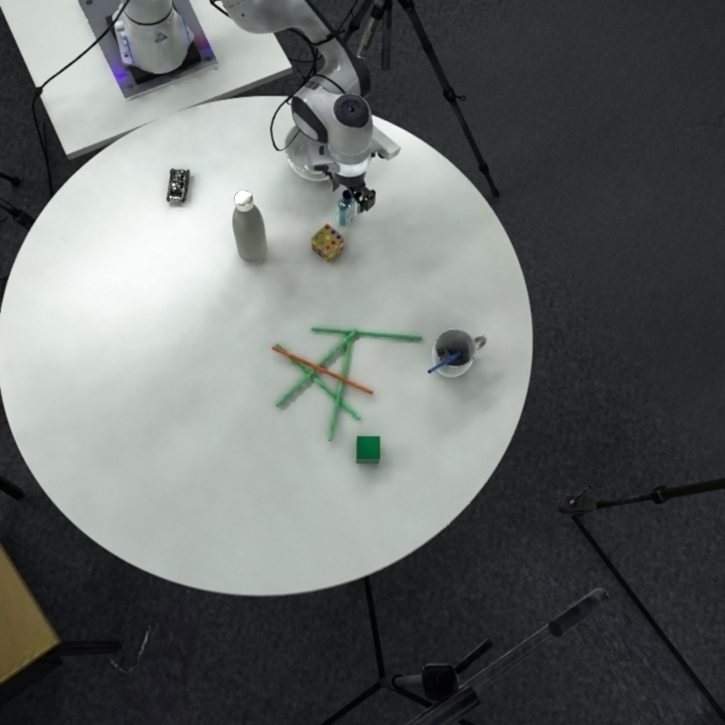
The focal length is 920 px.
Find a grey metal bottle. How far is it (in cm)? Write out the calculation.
Location: (245, 231)
Edge pixels: (234, 236), (265, 232)
Size in pixels = √((265 - 234)² + (236 - 232)²) = 31 px
Real size ≈ 6.8 cm
Distance = focal length · real size / size in pixels = 920 · 6.8 / 31 = 201.8 cm
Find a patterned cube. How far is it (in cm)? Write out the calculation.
Location: (326, 246)
Edge pixels: (317, 232), (337, 253)
Size in pixels = √((337 - 317)² + (253 - 232)²) = 29 px
Real size ≈ 6.8 cm
Distance = focal length · real size / size in pixels = 920 · 6.8 / 29 = 215.7 cm
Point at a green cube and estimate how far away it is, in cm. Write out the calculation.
Location: (373, 447)
Edge pixels: (368, 436), (368, 463)
Size in pixels = 463 - 436 = 27 px
Real size ≈ 5.9 cm
Distance = focal length · real size / size in pixels = 920 · 5.9 / 27 = 201.0 cm
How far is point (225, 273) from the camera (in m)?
2.106
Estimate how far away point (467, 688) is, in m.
1.070
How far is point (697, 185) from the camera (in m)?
3.081
